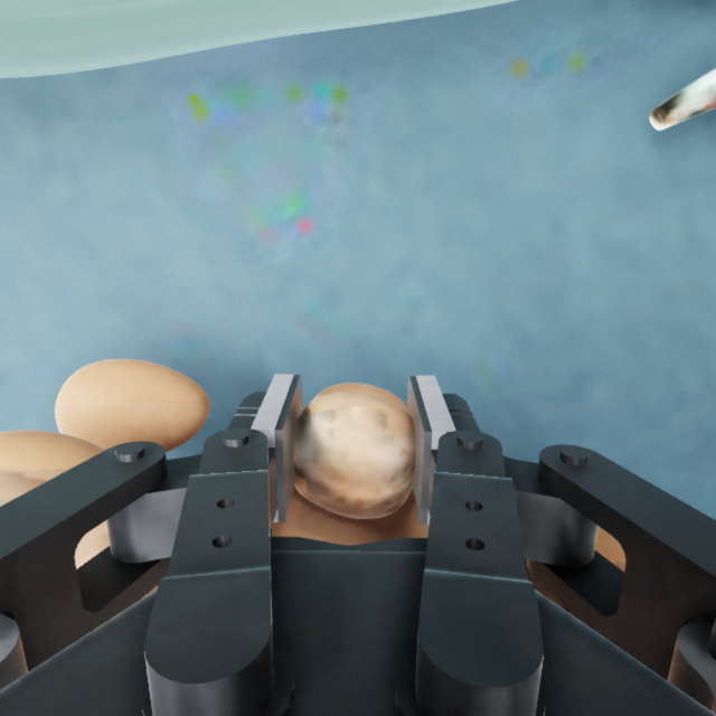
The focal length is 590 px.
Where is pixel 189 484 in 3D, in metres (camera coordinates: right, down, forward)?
(-0.025, 0.019, 0.089)

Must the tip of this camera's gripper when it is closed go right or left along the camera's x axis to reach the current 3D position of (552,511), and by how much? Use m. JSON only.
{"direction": "right", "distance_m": 0.036}

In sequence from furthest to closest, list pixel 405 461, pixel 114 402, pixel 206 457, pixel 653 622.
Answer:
pixel 114 402 > pixel 405 461 > pixel 206 457 > pixel 653 622

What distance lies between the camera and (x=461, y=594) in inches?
2.47

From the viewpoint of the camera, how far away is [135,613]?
0.235ft

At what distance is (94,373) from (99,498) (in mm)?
84

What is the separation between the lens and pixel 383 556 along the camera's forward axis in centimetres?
8.2

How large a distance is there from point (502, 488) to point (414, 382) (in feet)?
0.20

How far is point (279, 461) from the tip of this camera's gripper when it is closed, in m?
0.03

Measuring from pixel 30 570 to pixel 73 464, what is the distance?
4.7cm

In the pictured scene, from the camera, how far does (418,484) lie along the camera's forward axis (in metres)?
0.13

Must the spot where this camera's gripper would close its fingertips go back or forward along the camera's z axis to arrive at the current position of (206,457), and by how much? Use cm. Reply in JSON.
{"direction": "back", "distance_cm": 4.5}

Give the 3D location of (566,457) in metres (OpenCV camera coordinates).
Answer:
(0.037, 0.018, 0.106)

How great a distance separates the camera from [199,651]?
55mm

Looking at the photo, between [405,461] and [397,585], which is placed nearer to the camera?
[397,585]

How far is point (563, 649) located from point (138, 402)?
13.1 centimetres

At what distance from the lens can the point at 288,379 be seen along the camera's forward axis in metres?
0.15

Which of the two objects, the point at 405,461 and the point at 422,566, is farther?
the point at 405,461

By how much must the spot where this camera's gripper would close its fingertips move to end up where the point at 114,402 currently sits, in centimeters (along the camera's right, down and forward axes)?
(-6.7, -0.4, 1.1)

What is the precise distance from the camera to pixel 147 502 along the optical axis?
0.345 feet

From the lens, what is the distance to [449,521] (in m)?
0.08

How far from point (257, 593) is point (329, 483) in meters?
0.07

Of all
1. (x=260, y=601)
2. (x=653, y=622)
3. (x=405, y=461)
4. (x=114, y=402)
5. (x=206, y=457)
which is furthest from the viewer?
(x=114, y=402)

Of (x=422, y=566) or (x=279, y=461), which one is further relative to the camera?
(x=279, y=461)

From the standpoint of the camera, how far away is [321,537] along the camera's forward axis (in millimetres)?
138

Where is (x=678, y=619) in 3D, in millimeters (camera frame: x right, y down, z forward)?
(45, 37, 83)

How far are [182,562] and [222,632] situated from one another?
1.6cm
